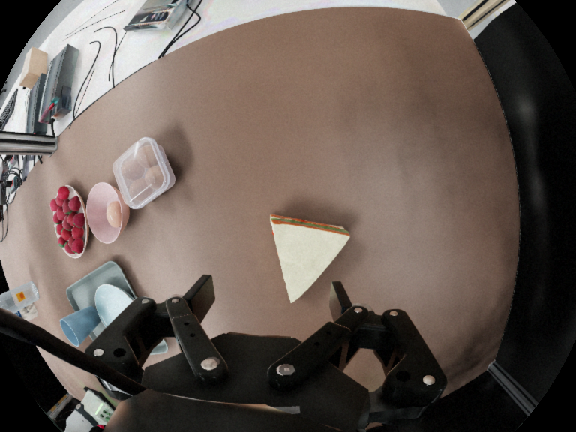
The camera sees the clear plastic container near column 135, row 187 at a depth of 11.0 inches.
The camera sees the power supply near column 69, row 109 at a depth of 12.4 inches.
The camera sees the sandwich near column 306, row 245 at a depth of 12.1 inches.
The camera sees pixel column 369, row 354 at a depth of 15.3 inches.
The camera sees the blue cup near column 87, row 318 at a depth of 13.4 inches.
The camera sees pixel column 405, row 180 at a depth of 13.4 inches.
